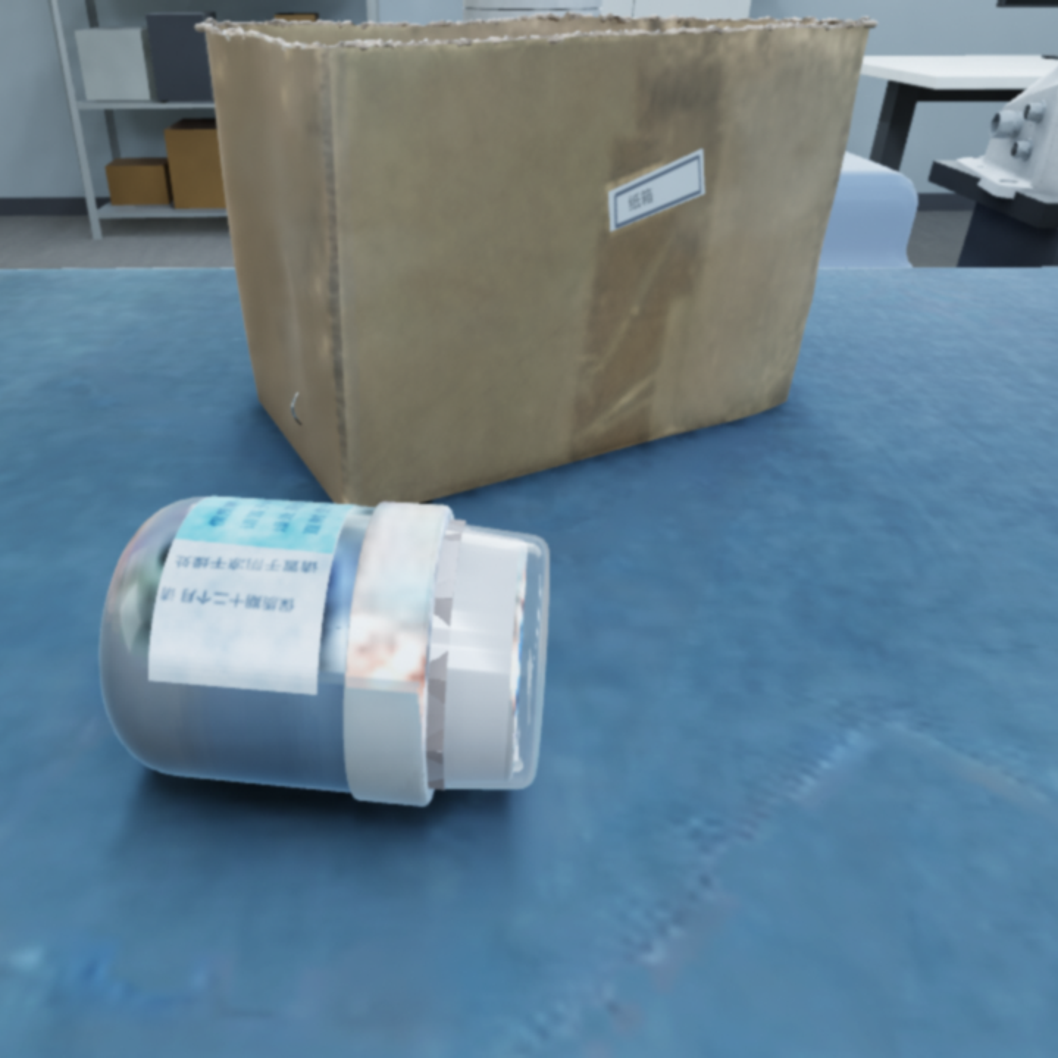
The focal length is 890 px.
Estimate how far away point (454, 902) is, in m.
0.191
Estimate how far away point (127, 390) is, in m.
0.435
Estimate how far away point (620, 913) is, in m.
0.189
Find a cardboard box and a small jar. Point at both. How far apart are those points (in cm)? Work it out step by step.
Cardboard box: pixel (450, 313), depth: about 30.2 cm
Small jar: pixel (234, 694), depth: about 18.0 cm
Difference across the image: about 11.6 cm
Depth difference = 30.2 - 18.0 = 12.2 cm
Total distance = sqrt(difference across the image^2 + depth difference^2) = sqrt(11.6^2 + 12.2^2) = 16.8 cm
